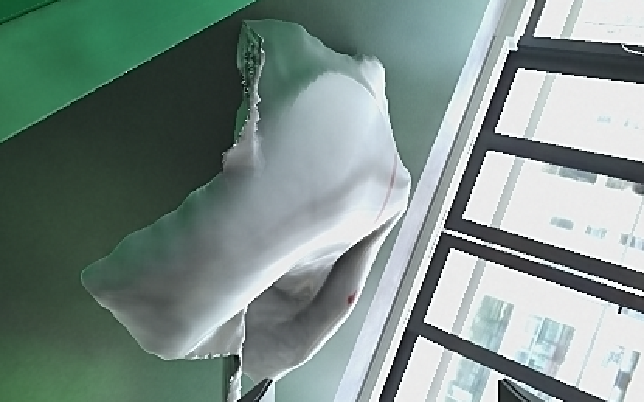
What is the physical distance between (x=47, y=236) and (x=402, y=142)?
33.1cm

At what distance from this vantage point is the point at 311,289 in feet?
0.85

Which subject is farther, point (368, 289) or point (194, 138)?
point (368, 289)

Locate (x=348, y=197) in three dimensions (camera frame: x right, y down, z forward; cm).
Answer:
(1.1, -0.1, 18.5)

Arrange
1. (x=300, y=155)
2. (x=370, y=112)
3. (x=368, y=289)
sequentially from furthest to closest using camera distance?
(x=368, y=289) > (x=370, y=112) > (x=300, y=155)

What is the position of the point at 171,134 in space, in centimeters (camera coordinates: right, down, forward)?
(-7.8, -3.4, 24.5)

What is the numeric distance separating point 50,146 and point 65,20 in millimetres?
137

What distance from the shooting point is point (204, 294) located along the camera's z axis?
3.98 inches

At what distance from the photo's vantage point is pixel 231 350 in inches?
5.67

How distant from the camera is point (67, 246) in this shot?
0.22 meters

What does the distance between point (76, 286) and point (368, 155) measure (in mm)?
157

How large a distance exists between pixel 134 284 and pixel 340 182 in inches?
4.01

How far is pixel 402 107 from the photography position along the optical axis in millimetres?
437

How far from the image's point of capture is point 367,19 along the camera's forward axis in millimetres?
355

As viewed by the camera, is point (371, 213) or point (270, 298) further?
point (270, 298)

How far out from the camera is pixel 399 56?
1.338ft

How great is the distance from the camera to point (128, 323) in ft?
0.32

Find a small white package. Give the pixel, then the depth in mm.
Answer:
[191, 269], 98 mm
